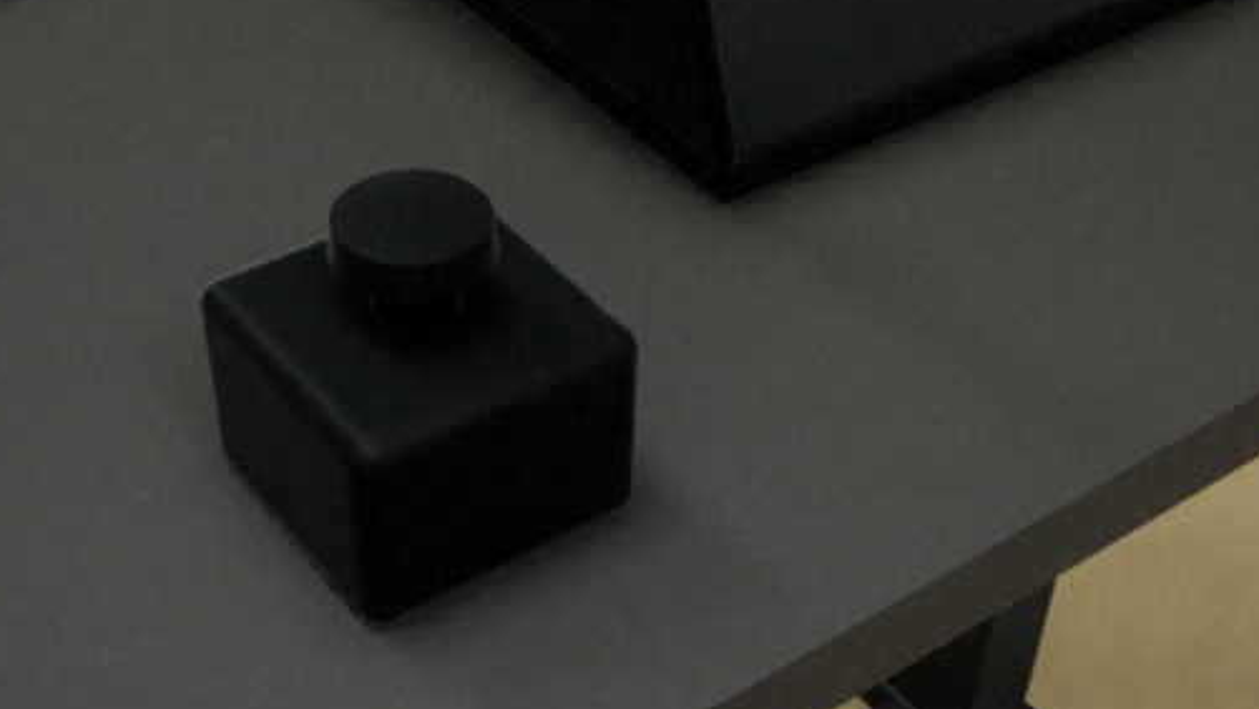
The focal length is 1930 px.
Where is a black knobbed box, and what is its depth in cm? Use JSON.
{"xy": [468, 436], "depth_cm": 43.9}
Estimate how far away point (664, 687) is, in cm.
45.6
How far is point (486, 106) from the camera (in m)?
0.633
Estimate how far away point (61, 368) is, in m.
0.533
